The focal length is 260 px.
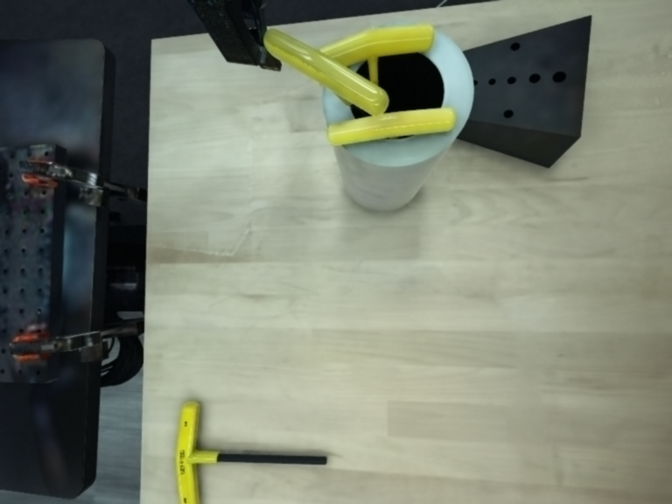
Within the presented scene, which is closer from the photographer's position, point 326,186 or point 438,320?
point 438,320

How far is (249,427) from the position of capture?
336 mm

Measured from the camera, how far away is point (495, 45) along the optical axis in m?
0.294

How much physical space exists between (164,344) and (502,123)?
19.39 inches

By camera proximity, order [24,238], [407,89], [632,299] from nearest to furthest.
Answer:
[407,89] < [632,299] < [24,238]

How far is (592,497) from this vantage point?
0.290 m

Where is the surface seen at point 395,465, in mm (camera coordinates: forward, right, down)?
(314, 71, 254)

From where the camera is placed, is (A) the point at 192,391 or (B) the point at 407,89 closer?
(B) the point at 407,89

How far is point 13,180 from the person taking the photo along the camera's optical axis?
1.122 feet

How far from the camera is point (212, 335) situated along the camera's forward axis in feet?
1.139

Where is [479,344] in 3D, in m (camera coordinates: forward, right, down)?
(0.311, 0.168, 0.109)

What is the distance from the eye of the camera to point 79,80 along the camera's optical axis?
35.5 centimetres

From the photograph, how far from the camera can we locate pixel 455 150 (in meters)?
0.325

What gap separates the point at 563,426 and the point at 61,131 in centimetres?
72.1

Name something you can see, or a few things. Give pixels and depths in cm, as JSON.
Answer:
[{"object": "yellow handled hex key", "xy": [362, 45], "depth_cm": 16.7}, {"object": "black hex key stand", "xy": [525, 106], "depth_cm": 28.1}]

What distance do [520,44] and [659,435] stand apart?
1.478ft

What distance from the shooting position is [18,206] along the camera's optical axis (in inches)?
13.33

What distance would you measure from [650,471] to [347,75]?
19.31 inches
